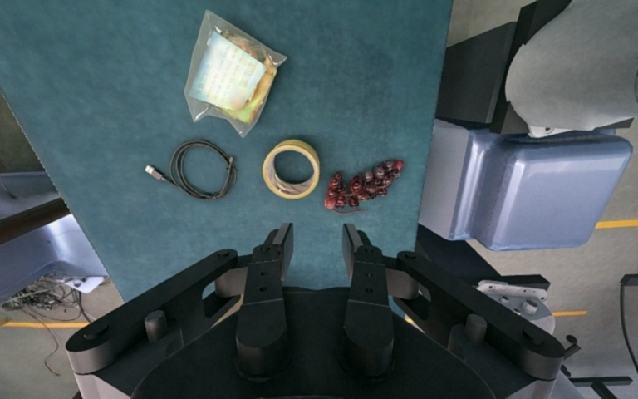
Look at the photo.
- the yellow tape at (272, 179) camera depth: 38 cm
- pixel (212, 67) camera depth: 31 cm
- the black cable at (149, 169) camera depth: 41 cm
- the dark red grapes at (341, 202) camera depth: 39 cm
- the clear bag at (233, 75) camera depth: 31 cm
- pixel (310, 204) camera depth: 44 cm
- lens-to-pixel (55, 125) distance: 38 cm
